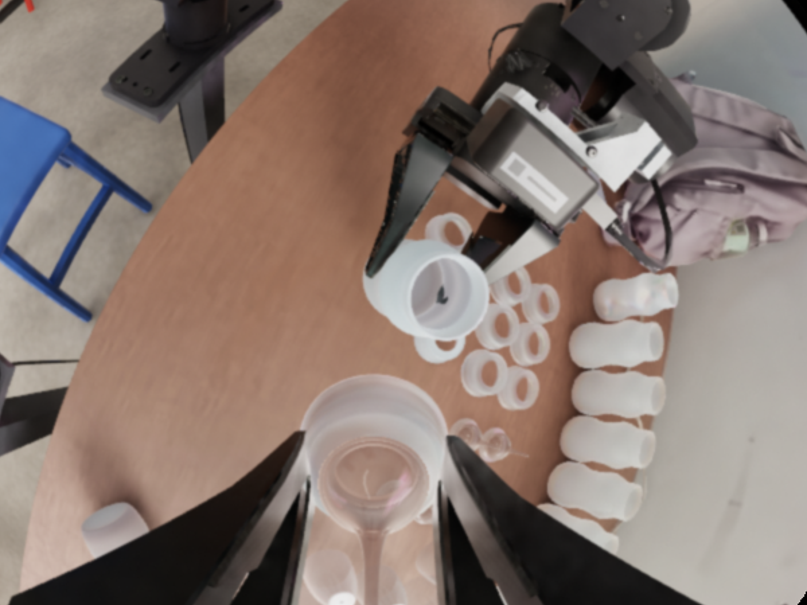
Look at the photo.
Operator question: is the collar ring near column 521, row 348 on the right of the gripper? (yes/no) yes
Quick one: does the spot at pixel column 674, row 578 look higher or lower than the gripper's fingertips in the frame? lower
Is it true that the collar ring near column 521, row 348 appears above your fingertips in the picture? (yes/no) yes
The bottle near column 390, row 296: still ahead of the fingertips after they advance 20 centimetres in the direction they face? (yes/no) no
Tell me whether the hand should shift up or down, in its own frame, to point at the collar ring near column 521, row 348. down
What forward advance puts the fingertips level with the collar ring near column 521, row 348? 22 centimetres
